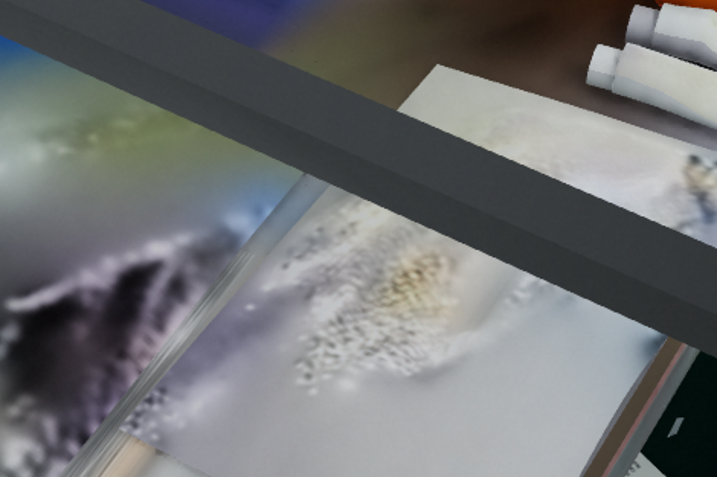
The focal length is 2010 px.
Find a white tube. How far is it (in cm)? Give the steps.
Location: (690, 81)
Opposite edges: (650, 104), (667, 54)
Size in pixels = sqrt((667 - 650)^2 + (104 - 54)^2) = 53 px
True size: about 3.4 cm
Depth = focal length * true size / size in pixels = 2010 * 3.4 / 53 = 128.9 cm
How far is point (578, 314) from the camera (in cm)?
117.5
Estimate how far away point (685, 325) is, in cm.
73.5
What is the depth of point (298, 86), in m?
0.796
